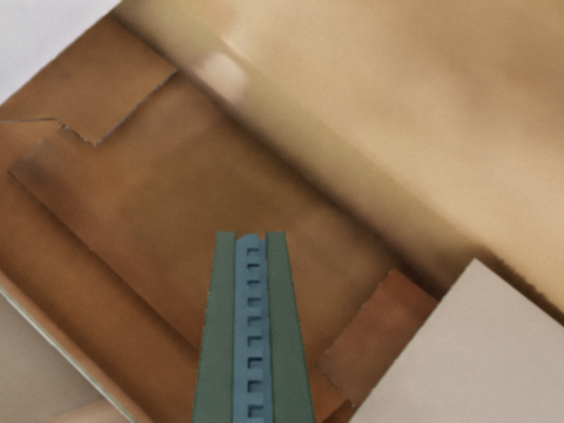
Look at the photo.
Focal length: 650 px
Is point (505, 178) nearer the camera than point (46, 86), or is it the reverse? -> point (505, 178)
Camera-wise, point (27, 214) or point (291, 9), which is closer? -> point (291, 9)
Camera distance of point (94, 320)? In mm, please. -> 191
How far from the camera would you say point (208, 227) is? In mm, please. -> 203
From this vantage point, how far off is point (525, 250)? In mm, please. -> 159
